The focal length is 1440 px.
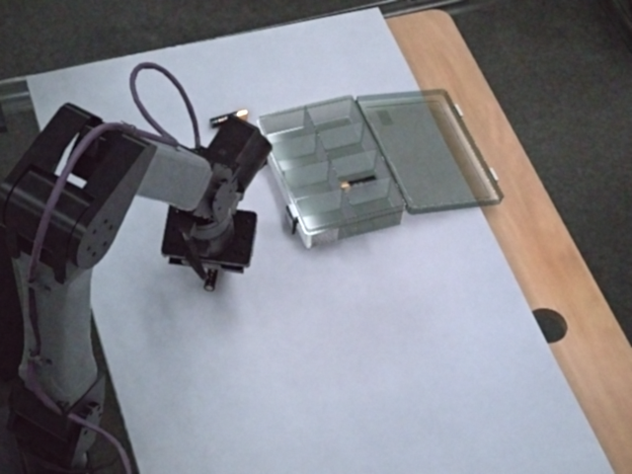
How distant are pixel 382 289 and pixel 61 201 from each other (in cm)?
59.0

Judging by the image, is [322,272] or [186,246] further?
[322,272]

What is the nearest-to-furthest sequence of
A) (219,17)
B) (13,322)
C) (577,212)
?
(13,322)
(577,212)
(219,17)

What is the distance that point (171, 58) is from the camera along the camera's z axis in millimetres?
1942

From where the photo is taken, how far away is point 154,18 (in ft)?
9.76

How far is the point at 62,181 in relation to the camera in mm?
1186

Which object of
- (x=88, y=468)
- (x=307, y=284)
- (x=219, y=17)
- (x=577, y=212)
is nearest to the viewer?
(x=88, y=468)

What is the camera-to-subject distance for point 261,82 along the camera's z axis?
1.92 meters

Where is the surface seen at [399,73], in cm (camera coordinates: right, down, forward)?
(11.3, -22.1, 194.6)

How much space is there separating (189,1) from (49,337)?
177.6 cm

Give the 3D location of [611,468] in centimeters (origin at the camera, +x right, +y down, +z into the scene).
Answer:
(32.8, 25.6, 159.3)

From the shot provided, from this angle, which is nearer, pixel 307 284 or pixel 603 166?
pixel 307 284

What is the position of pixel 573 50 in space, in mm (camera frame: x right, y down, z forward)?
(530, -384, 2965)

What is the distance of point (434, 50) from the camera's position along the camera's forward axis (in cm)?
200.5

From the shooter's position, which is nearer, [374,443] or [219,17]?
[374,443]

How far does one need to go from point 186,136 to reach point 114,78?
14.1cm

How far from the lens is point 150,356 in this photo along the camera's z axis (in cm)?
165.4

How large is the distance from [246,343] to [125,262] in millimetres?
186

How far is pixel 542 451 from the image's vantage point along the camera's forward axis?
160.2cm

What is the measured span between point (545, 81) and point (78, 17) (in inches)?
38.01

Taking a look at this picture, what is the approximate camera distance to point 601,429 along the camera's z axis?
5.406 feet

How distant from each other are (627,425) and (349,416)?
1.059 feet

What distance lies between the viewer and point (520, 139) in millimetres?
2810
